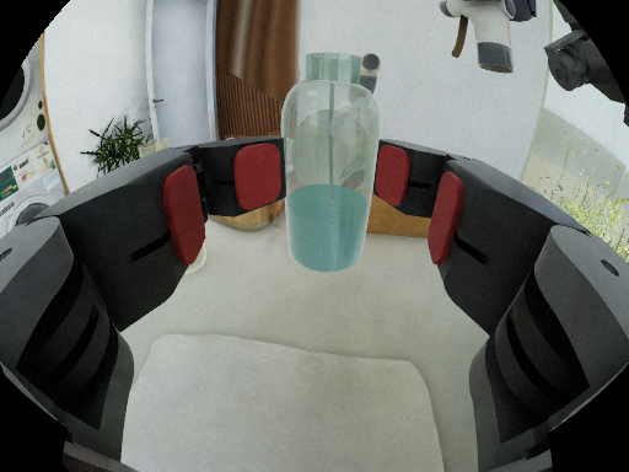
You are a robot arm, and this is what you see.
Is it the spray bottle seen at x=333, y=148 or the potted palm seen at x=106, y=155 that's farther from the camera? potted palm
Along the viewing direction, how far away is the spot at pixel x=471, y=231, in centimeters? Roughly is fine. 6
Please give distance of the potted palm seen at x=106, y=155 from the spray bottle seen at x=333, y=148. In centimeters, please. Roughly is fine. 193
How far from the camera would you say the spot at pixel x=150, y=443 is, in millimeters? 96
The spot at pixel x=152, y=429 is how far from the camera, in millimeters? 106
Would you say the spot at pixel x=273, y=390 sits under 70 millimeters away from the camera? nope
